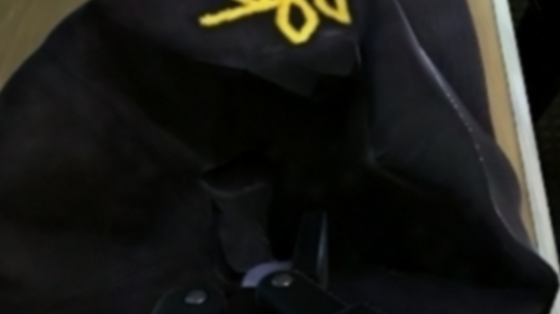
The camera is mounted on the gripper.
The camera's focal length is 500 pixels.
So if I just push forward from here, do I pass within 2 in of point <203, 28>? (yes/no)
no
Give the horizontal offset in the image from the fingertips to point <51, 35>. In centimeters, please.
Maybe 13.0 cm left.
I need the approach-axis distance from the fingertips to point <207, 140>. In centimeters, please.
About 1.9 cm, forward only.
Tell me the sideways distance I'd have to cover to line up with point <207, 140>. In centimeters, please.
From here, 8.8 cm left.
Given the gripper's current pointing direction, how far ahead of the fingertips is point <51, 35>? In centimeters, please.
0.7 cm more.
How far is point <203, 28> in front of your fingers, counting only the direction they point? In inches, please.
Close to 0.5 in.
